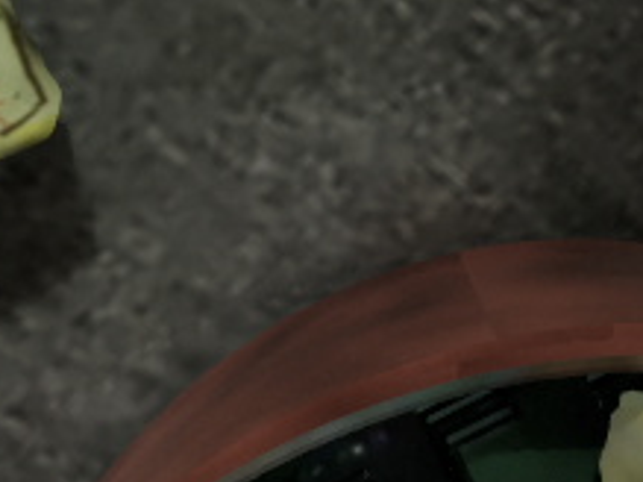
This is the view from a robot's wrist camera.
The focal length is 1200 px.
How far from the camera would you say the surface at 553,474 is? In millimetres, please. 186 millimetres
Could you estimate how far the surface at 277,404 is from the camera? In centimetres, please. 17.9 centimetres
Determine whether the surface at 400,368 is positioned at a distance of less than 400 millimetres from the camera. yep
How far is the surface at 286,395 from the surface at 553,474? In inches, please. 1.7 inches
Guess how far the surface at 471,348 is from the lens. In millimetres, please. 165 millimetres
